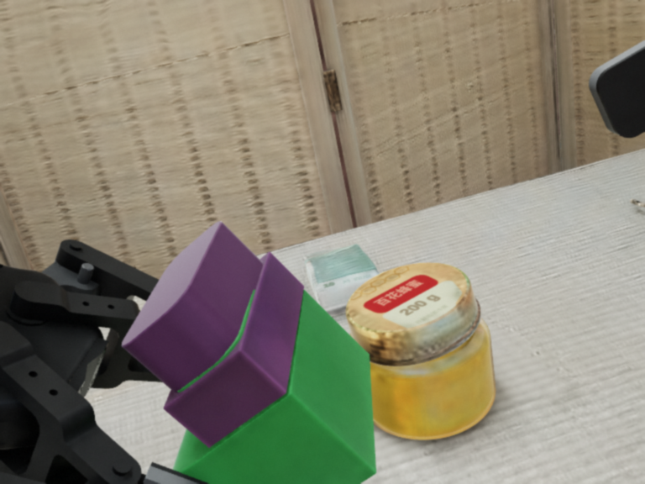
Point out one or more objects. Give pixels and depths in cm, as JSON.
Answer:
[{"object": "purple brick", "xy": [196, 332], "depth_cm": 17.7}]

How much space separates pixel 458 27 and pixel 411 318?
0.683m

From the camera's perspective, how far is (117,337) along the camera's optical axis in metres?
0.242

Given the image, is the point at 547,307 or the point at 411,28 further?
the point at 411,28

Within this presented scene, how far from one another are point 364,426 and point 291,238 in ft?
2.129

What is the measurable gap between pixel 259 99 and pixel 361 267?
1.084ft

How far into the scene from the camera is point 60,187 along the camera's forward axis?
86.0 cm

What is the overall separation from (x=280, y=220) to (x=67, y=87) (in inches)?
12.16

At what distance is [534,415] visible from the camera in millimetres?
373

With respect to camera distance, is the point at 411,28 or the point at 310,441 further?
the point at 411,28

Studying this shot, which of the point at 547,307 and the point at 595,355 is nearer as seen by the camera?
the point at 595,355

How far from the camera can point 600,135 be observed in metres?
1.060

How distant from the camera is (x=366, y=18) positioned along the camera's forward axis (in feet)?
2.617

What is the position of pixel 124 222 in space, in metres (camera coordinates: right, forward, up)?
(-0.262, 0.867, 0.026)

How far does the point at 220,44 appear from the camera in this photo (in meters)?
0.763

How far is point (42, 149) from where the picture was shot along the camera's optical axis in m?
0.842

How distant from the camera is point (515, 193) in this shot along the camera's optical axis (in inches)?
26.94

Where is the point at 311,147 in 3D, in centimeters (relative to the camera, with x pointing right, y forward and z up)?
(-1.4, 80.0, 11.6)
